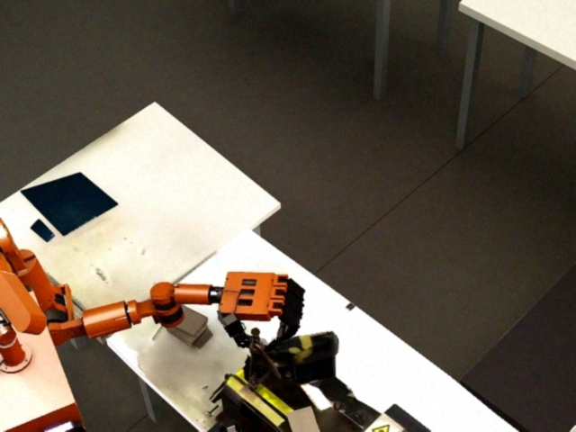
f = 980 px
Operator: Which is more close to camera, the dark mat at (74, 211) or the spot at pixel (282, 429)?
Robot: The spot at pixel (282, 429)
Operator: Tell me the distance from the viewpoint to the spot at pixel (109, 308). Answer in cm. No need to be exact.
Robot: About 244 cm
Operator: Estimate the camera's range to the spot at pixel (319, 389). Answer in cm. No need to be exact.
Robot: About 239 cm
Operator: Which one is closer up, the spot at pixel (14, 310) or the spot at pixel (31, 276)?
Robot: The spot at pixel (14, 310)
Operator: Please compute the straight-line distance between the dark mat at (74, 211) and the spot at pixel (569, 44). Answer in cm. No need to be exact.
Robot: About 179 cm
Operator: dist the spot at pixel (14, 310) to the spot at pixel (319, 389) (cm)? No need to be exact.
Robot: About 87 cm
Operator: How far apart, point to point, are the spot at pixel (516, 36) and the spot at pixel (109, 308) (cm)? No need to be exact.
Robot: About 187 cm
